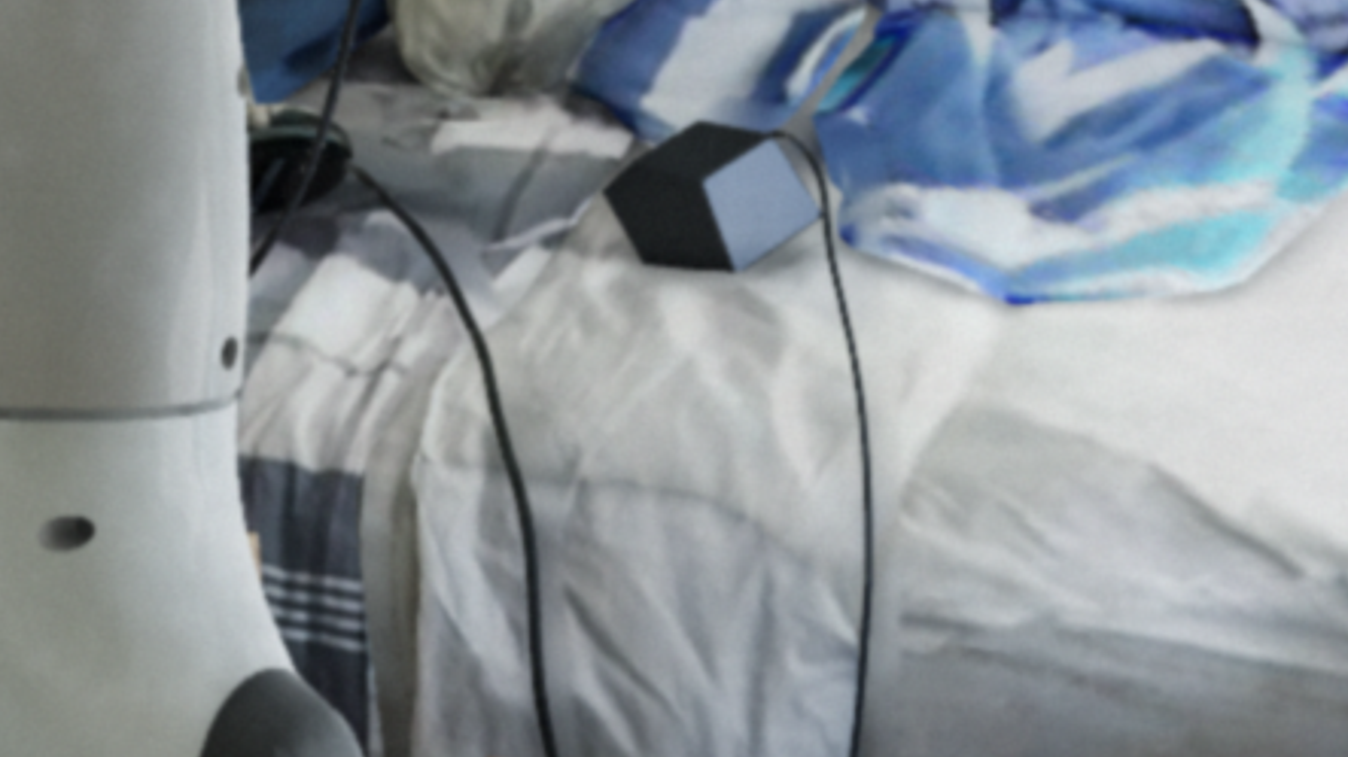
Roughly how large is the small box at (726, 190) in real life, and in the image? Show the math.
True size ≈ 10.1 cm
Edge pixels: (636, 249), (784, 153)
Size in pixels = sqrt((784 - 636)^2 + (249 - 153)^2) = 176 px
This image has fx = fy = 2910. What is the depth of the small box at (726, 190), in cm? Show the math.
Depth = focal length * true size / size in pixels = 2910 * 10.1 / 176 = 167.0 cm
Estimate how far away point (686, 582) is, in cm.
148.3
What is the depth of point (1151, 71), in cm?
189.9
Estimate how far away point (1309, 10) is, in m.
1.940
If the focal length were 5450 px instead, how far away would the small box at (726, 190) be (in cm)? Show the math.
Depth = focal length * true size / size in pixels = 5450 * 10.1 / 176 = 312.8 cm
